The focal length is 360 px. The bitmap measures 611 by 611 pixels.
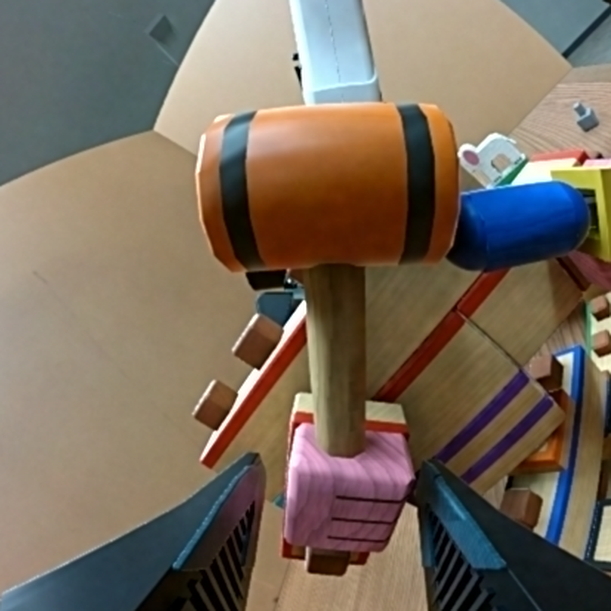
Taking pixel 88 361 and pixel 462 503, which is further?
pixel 88 361

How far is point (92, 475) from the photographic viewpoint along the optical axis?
13.40 inches

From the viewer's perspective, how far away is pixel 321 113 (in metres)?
0.05

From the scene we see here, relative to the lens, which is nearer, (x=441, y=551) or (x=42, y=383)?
(x=441, y=551)

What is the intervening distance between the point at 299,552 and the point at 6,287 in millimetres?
565

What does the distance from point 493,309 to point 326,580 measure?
0.35 meters

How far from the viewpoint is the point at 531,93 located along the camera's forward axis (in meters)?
0.62

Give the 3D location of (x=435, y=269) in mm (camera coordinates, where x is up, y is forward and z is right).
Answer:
(10, 91, 34)

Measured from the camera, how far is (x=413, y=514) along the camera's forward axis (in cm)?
26.7

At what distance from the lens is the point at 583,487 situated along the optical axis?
0.10m

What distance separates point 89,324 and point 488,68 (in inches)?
36.83

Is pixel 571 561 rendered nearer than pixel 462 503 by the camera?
Yes

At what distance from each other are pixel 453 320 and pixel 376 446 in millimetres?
41

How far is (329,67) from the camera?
22.1 cm

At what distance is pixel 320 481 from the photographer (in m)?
0.07

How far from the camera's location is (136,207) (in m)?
0.69

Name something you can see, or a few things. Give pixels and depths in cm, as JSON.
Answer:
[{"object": "mallet", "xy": [269, 188], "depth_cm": 4.9}]

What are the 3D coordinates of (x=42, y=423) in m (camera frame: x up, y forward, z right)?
(-0.131, 0.343, -0.326)
